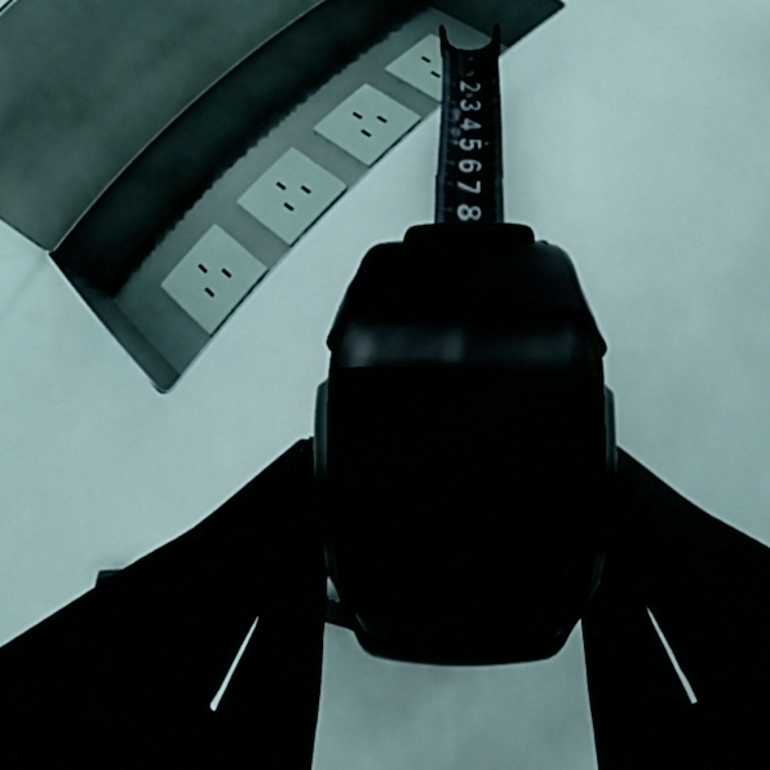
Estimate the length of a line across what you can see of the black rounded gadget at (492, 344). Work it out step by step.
Physical span ~ 4.1 cm
Edges: (326, 344), (605, 344)
Span in the image = 605 - 326 = 279 px
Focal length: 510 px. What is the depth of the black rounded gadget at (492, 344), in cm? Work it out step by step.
Depth = focal length * physical span / span in the image = 510 * 4.1 / 279 = 7.5 cm
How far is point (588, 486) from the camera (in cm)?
6.2
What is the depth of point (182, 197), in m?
0.265
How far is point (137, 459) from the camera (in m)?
0.177
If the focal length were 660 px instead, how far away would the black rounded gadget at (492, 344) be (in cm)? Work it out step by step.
Depth = focal length * physical span / span in the image = 660 * 4.1 / 279 = 9.7 cm
